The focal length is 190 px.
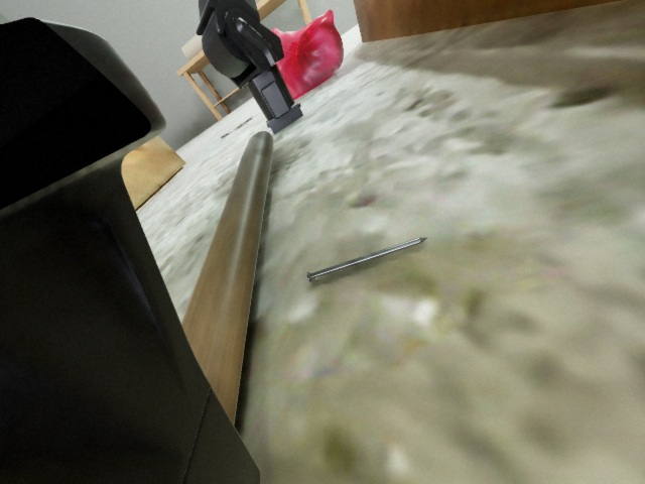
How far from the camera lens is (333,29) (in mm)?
422

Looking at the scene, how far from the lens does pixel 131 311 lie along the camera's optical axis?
2.1 cm

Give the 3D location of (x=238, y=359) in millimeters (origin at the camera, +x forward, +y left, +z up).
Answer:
(60, 27, -37)

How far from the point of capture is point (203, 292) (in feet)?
0.24

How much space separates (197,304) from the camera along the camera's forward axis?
0.07 metres

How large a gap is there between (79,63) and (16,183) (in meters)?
0.02

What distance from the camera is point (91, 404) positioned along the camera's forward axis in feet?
0.06

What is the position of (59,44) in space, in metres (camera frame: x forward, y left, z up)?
(0.010, 0.015, 0.011)

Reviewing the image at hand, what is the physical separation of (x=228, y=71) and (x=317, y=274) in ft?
1.17

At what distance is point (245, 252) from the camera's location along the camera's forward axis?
0.09 meters

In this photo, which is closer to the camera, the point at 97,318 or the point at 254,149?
the point at 97,318

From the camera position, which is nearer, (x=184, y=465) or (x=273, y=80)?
(x=184, y=465)

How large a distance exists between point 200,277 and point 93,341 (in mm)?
72

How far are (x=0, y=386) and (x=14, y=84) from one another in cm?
2.1

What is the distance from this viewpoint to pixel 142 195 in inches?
20.30

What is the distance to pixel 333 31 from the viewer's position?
1.384ft

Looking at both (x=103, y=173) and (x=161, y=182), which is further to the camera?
(x=161, y=182)
